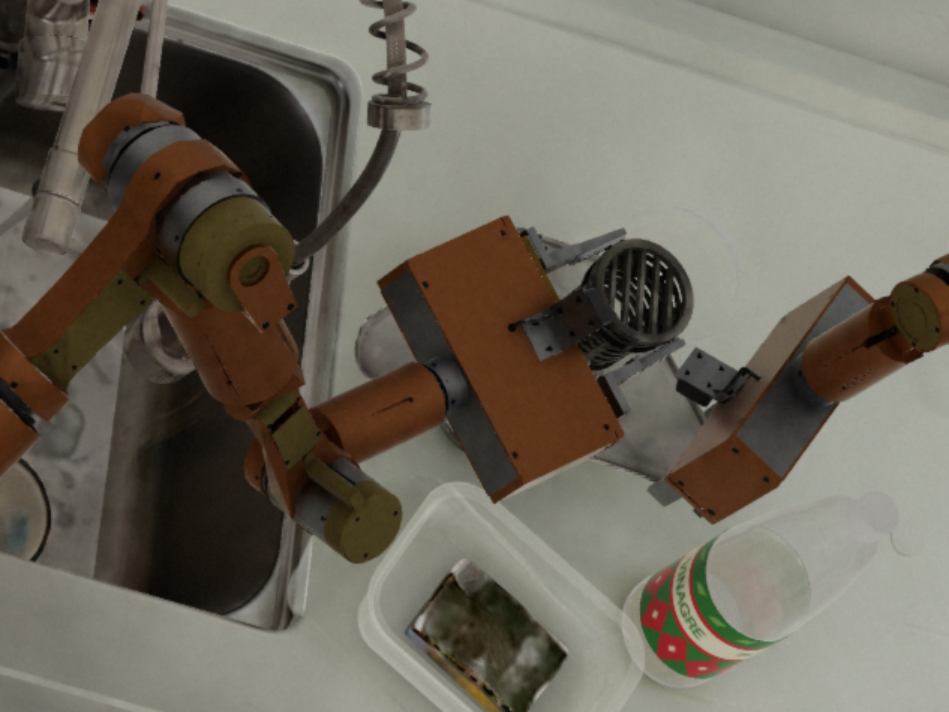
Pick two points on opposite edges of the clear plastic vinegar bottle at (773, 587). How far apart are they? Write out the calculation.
Actual span ≈ 7.6 cm
Endpoints: (737, 524), (798, 629)
Apparent span = √((798 - 737)² + (629 - 524)²) = 121 px
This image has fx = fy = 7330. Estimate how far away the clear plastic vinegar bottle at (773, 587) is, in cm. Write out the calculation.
Depth = focal length · actual span / apparent span = 7330 · 7.6 / 121 = 460.4 cm
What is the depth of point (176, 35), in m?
4.824
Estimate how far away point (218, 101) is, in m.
4.885
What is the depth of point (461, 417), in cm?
451.0
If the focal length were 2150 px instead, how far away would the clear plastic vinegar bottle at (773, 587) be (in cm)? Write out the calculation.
Depth = focal length · actual span / apparent span = 2150 · 7.6 / 121 = 135.0 cm
